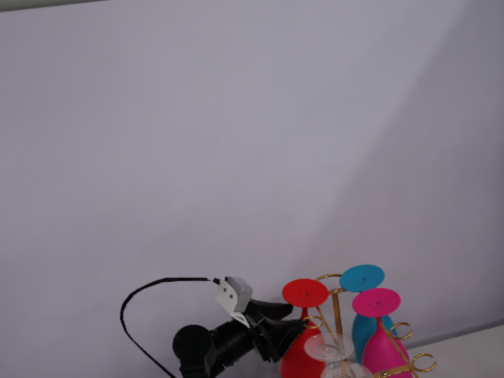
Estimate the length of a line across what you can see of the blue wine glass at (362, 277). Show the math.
True size ~ 7.5 cm
Endpoints: (340, 284), (382, 271)
Size in the image = sqrt((382 - 340)**2 + (284 - 271)**2) = 44 px
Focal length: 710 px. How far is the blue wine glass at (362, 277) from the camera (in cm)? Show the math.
Distance from the camera = focal length * true size / size in the image = 710 * 7.5 / 44 = 121.0 cm
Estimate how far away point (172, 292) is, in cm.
139.8
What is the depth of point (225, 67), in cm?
128.1
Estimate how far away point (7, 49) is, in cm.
116.2
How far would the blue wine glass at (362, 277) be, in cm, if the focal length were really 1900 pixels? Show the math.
Distance from the camera = focal length * true size / size in the image = 1900 * 7.5 / 44 = 323.9 cm
